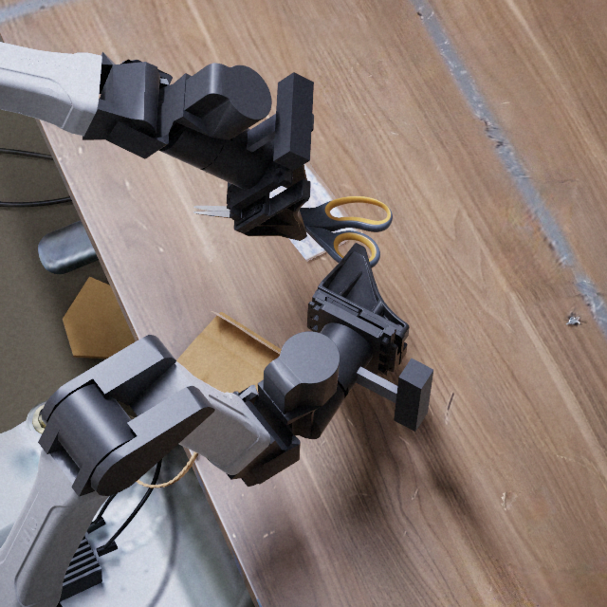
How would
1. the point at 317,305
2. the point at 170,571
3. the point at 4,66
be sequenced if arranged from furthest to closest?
the point at 170,571
the point at 317,305
the point at 4,66

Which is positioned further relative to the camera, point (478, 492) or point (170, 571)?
point (170, 571)

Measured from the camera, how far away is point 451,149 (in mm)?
2694

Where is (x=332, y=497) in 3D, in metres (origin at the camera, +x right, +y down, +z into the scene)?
(0.030, 0.200, 2.483)

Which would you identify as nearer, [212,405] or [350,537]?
[212,405]

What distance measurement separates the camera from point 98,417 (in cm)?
209.4

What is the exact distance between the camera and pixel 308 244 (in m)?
2.630

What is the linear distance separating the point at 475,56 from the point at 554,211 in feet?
0.734

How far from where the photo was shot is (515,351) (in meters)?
2.568

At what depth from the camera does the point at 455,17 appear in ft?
9.133

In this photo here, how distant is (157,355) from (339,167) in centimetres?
61.2

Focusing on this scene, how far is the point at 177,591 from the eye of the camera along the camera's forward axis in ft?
9.754

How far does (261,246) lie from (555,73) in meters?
0.405

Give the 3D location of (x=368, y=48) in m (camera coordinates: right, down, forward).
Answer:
(0.075, -0.292, 2.761)

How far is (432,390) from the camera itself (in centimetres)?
254.5

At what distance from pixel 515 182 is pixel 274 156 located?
46.2 centimetres

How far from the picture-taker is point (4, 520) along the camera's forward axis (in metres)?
2.980

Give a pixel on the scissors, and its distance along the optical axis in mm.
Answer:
(318, 223), 2461 mm
